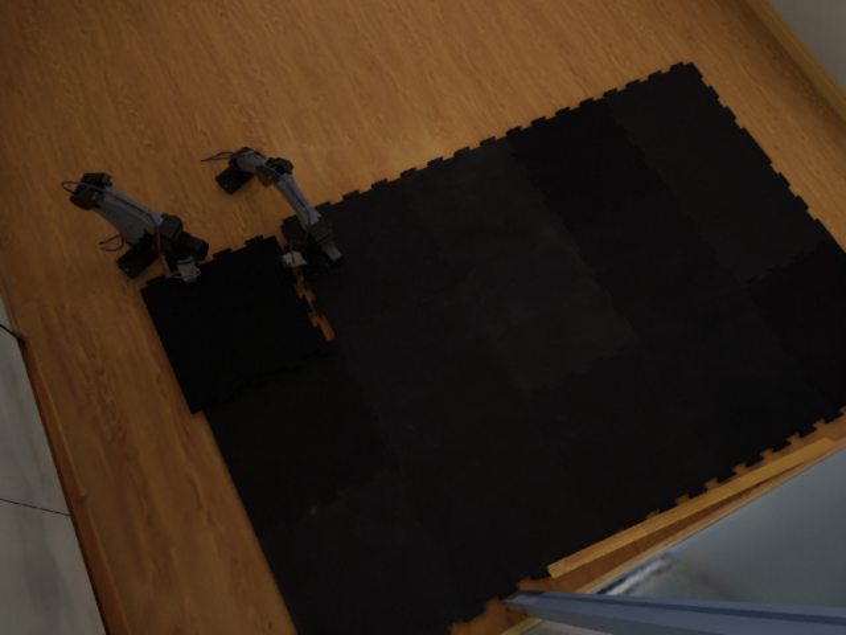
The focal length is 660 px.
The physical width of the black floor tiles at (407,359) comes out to 0.48 m.
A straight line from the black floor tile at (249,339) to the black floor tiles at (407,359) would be 0.53 m long.
